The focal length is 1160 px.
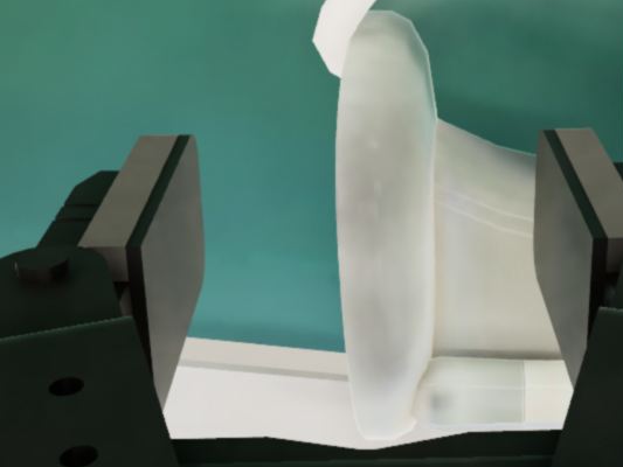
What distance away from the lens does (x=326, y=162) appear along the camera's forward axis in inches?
9.78

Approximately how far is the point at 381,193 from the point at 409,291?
1.9 cm

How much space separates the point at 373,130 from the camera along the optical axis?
0.18 meters

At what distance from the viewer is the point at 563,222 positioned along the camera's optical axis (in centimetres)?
13.6

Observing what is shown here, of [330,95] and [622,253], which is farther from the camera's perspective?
[330,95]

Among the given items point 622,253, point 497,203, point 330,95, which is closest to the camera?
point 622,253

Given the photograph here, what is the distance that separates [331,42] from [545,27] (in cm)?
6.0

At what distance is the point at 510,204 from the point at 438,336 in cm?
2.7

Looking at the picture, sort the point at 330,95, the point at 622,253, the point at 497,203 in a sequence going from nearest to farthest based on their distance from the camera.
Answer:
1. the point at 622,253
2. the point at 497,203
3. the point at 330,95

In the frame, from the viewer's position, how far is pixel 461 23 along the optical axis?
0.775ft

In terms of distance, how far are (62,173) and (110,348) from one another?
0.17 m

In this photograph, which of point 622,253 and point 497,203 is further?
point 497,203

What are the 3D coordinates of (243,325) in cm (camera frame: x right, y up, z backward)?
(-1.5, -2.0, -26.3)

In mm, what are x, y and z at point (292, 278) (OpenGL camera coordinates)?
(-4, -10, -258)

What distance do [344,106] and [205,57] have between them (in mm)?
71

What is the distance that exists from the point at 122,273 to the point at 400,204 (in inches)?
2.50

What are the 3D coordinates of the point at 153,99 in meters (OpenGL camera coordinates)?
(-0.033, 0.028, -0.245)

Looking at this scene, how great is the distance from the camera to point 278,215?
0.831ft

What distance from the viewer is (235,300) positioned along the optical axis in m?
0.26

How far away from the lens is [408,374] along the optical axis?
19.5 cm

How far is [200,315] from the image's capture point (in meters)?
0.26

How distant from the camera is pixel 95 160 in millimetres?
251
